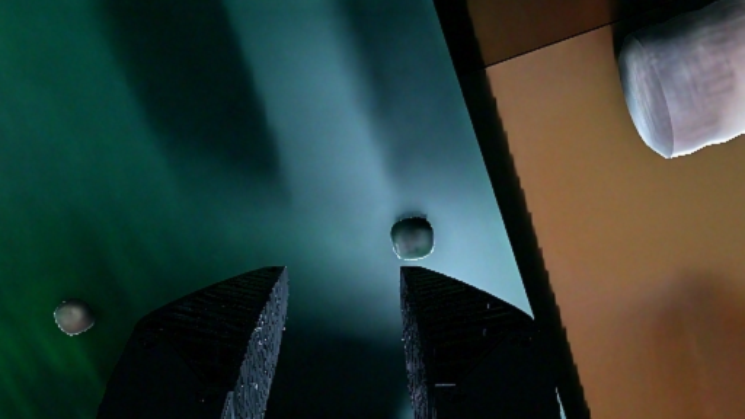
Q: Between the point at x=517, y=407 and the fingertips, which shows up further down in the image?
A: the point at x=517, y=407
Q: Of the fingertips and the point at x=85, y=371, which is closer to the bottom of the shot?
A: the point at x=85, y=371
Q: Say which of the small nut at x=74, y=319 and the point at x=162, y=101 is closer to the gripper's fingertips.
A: point at x=162, y=101
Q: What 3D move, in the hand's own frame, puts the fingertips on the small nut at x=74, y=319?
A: 9.0 cm to the left, then 3.0 cm down, then 2.8 cm forward
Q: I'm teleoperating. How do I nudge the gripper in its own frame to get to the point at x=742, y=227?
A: 20.8 cm to the right, then 7.0 cm down, then 19.0 cm forward
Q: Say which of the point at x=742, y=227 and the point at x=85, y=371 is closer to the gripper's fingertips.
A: point at x=85, y=371
